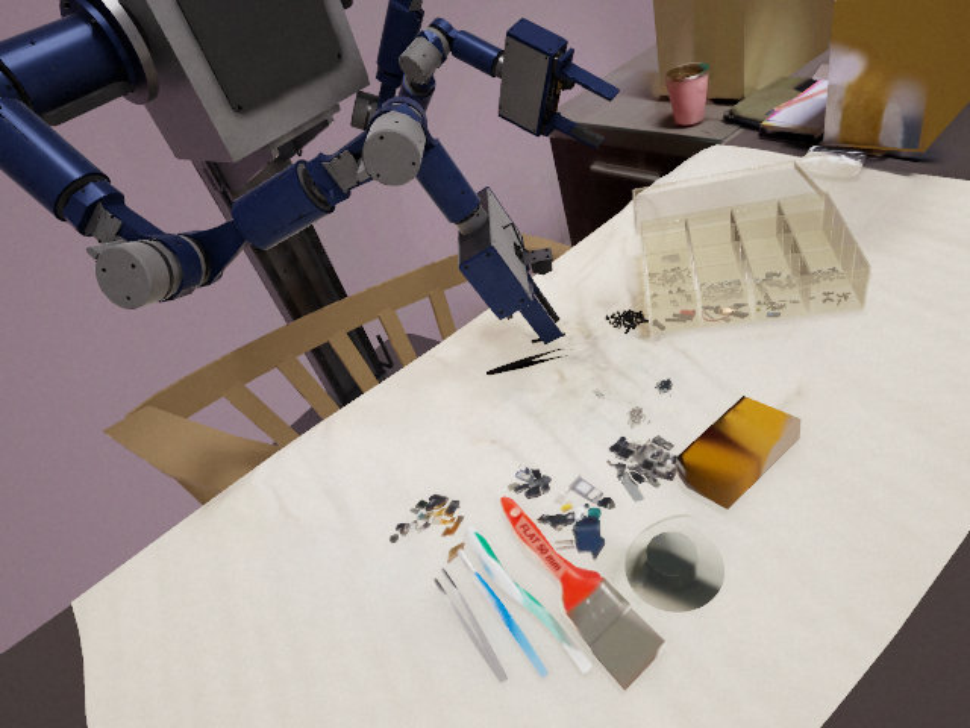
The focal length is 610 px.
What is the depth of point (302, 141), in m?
1.070
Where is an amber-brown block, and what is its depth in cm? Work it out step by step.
Location: (720, 460)
Edge pixels: (694, 491), (775, 409)
Span in pixels = √((775 − 694)² + (491 − 409)²) = 115 px
Physical span ≈ 11.3 cm
Depth = focal length × physical span / span in pixels = 610 × 11.3 / 115 = 59.9 cm
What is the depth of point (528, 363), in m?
0.776
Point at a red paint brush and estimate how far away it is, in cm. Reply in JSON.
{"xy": [629, 642], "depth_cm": 47.4}
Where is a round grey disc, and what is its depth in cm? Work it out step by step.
Location: (687, 580)
Edge pixels: (624, 568), (724, 568)
Span in pixels = 724 − 624 = 100 px
Physical span ≈ 8.1 cm
Depth = focal length × physical span / span in pixels = 610 × 8.1 / 100 = 49.4 cm
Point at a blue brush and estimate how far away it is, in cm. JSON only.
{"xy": [525, 645], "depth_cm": 49.7}
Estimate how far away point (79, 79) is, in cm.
74.1
